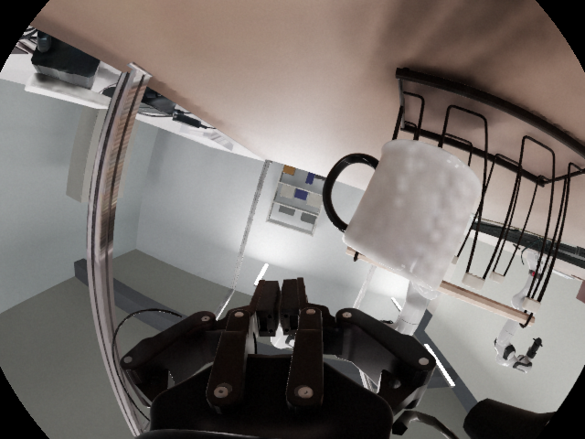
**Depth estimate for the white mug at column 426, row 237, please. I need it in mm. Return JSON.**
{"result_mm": 118}

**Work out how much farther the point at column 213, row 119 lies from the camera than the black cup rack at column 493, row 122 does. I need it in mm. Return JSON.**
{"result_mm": 477}

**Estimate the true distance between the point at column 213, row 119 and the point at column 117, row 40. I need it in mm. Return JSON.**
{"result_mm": 463}

